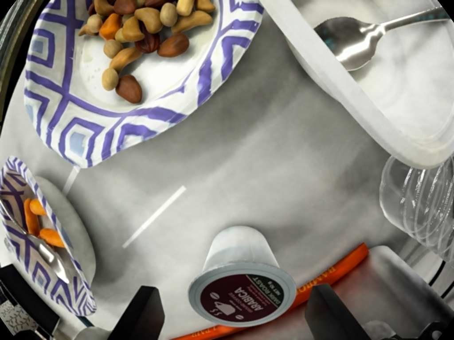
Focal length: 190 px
(1) Please find the distance between the loose peanut at pixel (109, 72) and the gripper's fingertips. Give it in m. Leave out the unit.
Solution: 0.127
(2) What lateral and vertical jog brings the TCP onto the line toward the loose almond at pixel (179, 47) in m? Leave out the unit. Count right and up as positive.
Solution: -0.028, 0.118
(3) From the tips of the fingers, how far forward along the approach axis is the loose almond at pixel (179, 47) in m? Leave out the unit.
Solution: 0.022
